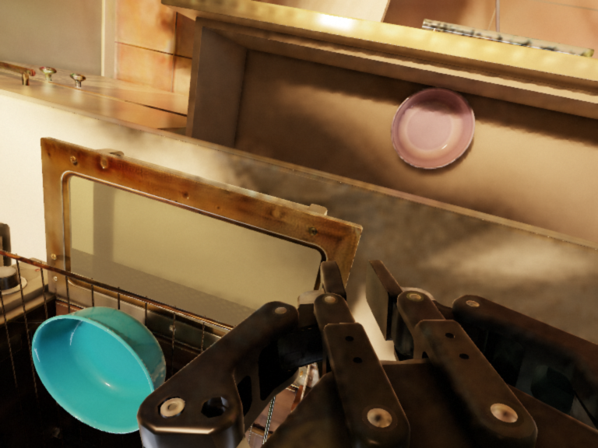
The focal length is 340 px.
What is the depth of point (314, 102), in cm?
56.3
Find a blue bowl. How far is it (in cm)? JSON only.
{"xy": [112, 385], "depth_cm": 31.8}
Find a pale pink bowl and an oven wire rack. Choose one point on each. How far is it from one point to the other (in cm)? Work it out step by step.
Pale pink bowl: at (423, 136), depth ≈ 53.3 cm
Oven wire rack: at (205, 319), depth ≈ 26.9 cm
Offset in the image plane ≈ 34.5 cm
Depth offset = 53.3 - 26.9 = 26.4 cm
Distance = √(offset in the image plane² + depth offset²) = √(34.5² + 26.4²) = 43.4 cm
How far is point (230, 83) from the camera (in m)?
0.541
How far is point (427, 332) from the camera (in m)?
0.097
